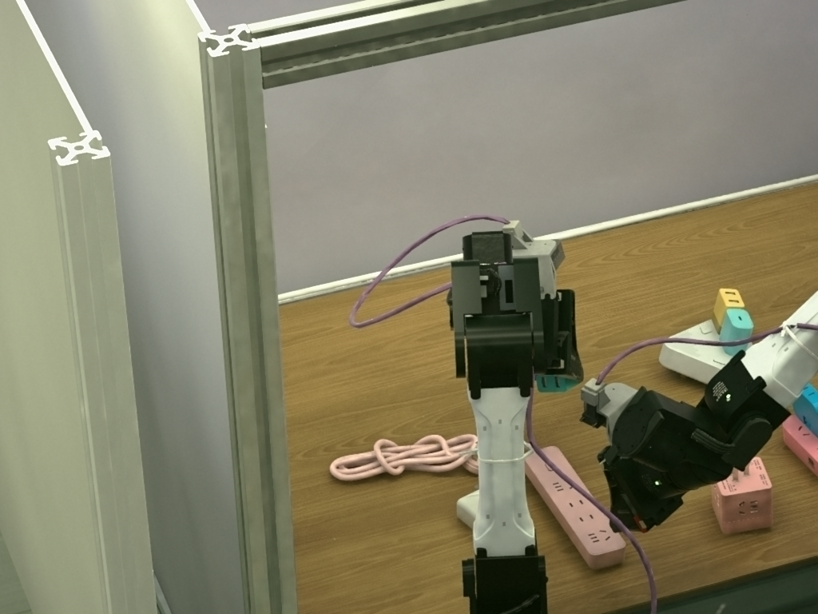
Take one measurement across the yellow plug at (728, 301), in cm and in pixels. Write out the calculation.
Actual size ≈ 5.0 cm
Edges: (711, 320), (738, 291)
Size in pixels = √((738 − 711)² + (320 − 291)²) = 40 px
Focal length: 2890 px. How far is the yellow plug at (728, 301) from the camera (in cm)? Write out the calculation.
Depth = focal length × actual size ÷ size in pixels = 2890 × 5.0 ÷ 40 = 361.2 cm
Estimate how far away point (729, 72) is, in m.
3.80
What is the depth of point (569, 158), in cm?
378.3
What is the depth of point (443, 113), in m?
3.67
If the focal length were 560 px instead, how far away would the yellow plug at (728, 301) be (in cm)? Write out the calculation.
Depth = focal length × actual size ÷ size in pixels = 560 × 5.0 ÷ 40 = 70.0 cm
